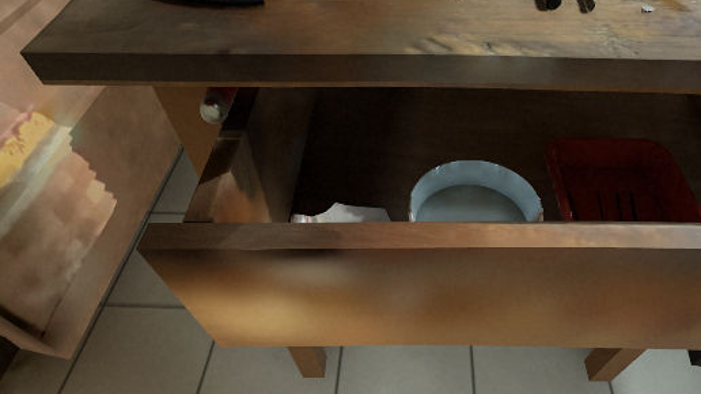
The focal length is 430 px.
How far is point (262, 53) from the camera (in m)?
0.28
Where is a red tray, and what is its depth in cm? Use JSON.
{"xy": [605, 175], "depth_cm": 48.0}
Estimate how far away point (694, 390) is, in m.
0.99
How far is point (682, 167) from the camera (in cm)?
49.2
